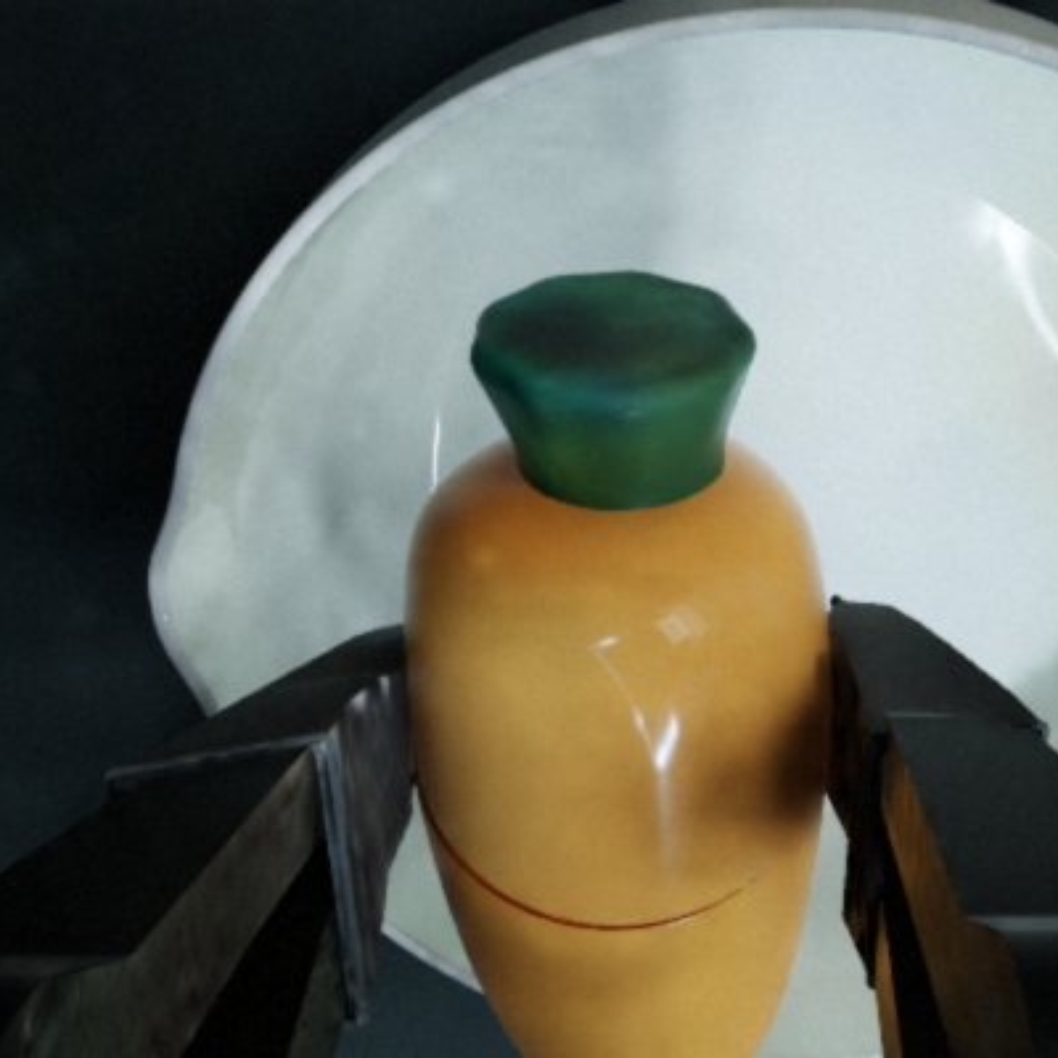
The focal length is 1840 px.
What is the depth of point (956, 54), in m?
0.168
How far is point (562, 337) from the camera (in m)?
0.135
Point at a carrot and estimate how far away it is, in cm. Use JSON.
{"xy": [649, 696], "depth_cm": 13.4}
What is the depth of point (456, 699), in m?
0.139
